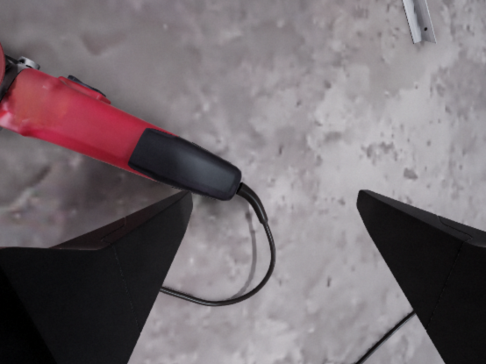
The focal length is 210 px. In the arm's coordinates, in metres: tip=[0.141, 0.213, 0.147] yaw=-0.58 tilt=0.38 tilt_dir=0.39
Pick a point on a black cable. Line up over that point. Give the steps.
Black cable: pixel (258, 210)
Going straight down, the gripper lands at: (238, 173)
Offset right in the picture ≈ 0.015 m
Offset up in the picture ≈ -0.036 m
Picture right, in the arm's axes = (cos(yaw), sin(yaw)) = (cos(-0.58), sin(-0.58)) = (0.836, -0.548)
Picture up, in the arm's axes = (-sin(yaw), cos(yaw)) = (0.548, 0.836)
Move = offset right * picture right + offset up * picture up = 0.015 * (0.836, -0.548) + (-0.036) * (0.548, 0.836) = (-0.007, -0.038) m
Goal = tip + move = (0.141, 0.213) + (-0.007, -0.038) = (0.134, 0.175) m
Length of the move = sqrt((-0.007)^2 + (-0.038)^2) = 0.039 m
Lined up before the move (within 0.02 m)? 0.039 >= 0.02, so no
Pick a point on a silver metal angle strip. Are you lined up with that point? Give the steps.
Silver metal angle strip: pixel (416, 15)
Going straight down, the gripper lands at: (238, 173)
Offset right in the picture ≈ 0.270 m
Offset up in the picture ≈ 0.233 m
Picture right, in the arm's axes = (cos(yaw), sin(yaw)) = (cos(-0.58), sin(-0.58)) = (0.836, -0.548)
Picture up, in the arm's axes = (-sin(yaw), cos(yaw)) = (0.548, 0.836)
Move = offset right * picture right + offset up * picture up = 0.270 * (0.836, -0.548) + 0.233 * (0.548, 0.836) = (0.353, 0.047) m
Goal = tip + move = (0.141, 0.213) + (0.353, 0.047) = (0.494, 0.260) m
Length of the move = sqrt(0.353^2 + 0.047^2) = 0.356 m
Lined up (within 0.02 m)? 0.356 >= 0.02, so no
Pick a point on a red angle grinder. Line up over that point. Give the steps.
Red angle grinder: pixel (22, 103)
Going straight down, the gripper lands at: (238, 173)
Offset right in the picture ≈ -0.176 m
Offset up in the picture ≈ 0.064 m
Picture right, in the arm's axes = (cos(yaw), sin(yaw)) = (cos(-0.58), sin(-0.58)) = (0.836, -0.548)
Picture up, in the arm's axes = (-sin(yaw), cos(yaw)) = (0.548, 0.836)
Move = offset right * picture right + offset up * picture up = -0.176 * (0.836, -0.548) + 0.064 * (0.548, 0.836) = (-0.112, 0.150) m
Goal = tip + move = (0.141, 0.213) + (-0.112, 0.150) = (0.029, 0.363) m
Length of the move = sqrt((-0.112)^2 + 0.150^2) = 0.187 m
Lined up before the move (within 0.02 m)? 0.187 >= 0.02, so no
